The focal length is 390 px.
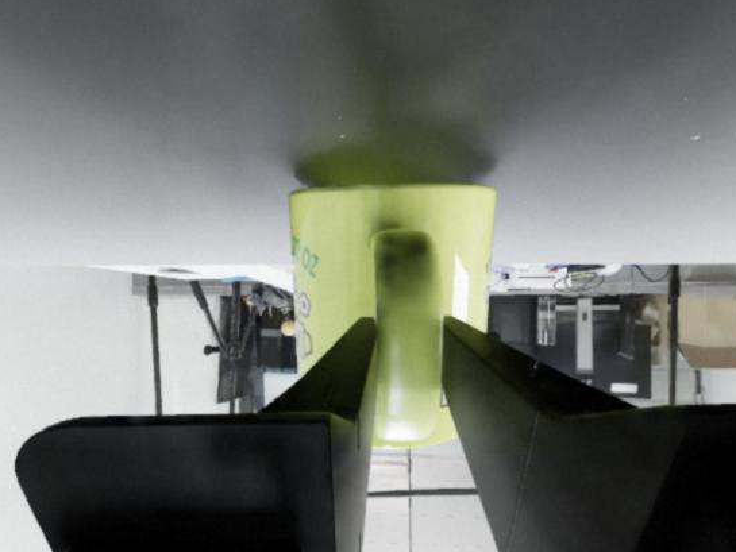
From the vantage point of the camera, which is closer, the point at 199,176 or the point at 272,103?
the point at 272,103

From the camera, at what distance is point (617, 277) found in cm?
165.1

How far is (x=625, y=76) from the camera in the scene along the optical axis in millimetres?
100

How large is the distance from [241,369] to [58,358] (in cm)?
72.8

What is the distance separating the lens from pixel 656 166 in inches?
6.60

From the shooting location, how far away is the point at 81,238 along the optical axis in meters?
0.334

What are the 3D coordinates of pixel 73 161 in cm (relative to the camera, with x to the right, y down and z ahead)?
(-11.4, -4.4, 15.3)

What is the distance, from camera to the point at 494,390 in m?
0.071

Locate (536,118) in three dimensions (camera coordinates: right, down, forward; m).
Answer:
(0.051, -0.047, 0.122)

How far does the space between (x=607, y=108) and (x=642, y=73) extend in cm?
1.8

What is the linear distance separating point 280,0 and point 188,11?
18 mm

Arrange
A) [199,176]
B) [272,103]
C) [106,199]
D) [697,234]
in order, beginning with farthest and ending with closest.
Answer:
[697,234]
[106,199]
[199,176]
[272,103]

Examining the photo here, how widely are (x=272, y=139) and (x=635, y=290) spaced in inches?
74.28

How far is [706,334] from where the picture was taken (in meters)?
1.494

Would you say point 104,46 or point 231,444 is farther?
point 104,46

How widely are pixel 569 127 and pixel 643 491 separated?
119mm

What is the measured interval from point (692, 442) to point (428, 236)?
0.261 feet

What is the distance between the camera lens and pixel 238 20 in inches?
3.10

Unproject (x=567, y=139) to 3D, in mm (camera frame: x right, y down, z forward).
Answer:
(69, -46, 138)

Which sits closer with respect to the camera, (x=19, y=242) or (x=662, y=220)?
(x=662, y=220)

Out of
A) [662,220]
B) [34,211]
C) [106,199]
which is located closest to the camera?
[106,199]

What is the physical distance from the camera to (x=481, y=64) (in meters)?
0.094

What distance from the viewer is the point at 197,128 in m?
0.126
